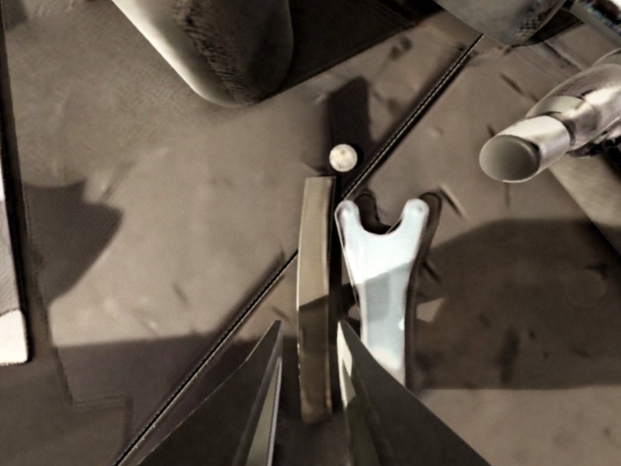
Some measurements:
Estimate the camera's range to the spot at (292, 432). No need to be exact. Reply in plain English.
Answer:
13 centimeters from the camera.
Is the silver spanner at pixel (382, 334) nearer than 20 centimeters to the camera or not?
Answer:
yep
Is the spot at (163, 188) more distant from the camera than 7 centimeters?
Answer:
yep
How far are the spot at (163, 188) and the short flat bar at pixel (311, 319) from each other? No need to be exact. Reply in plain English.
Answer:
Around 10 centimeters.
